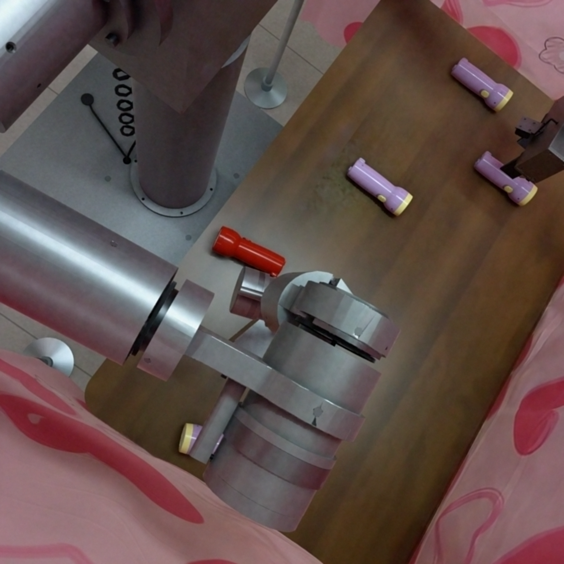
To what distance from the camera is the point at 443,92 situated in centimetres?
109.4

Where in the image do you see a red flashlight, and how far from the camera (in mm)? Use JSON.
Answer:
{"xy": [259, 256], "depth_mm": 924}

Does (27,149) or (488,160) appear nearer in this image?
(488,160)

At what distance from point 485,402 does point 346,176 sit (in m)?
0.474

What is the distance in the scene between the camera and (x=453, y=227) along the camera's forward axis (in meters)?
1.052

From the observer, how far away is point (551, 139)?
0.842m

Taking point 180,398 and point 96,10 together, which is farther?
point 180,398

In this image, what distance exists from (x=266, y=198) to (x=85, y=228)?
68.4 centimetres

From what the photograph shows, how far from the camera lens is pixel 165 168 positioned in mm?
1028

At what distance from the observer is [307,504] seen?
33.3 cm

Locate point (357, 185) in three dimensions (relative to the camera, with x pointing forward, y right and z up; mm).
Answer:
(1023, 137, 175)

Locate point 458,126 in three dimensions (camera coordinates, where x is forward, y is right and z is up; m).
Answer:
(1.089, 0.340, 0.299)

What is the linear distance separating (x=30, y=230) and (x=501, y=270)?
93.5cm

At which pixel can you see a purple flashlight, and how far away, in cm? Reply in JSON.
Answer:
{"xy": [524, 187], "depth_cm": 104.8}

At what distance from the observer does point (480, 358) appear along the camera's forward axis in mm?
1021

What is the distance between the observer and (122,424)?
2.866 feet

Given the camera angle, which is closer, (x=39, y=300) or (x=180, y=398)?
(x=39, y=300)

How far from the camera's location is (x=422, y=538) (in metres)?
0.947

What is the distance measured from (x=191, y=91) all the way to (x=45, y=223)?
0.339m
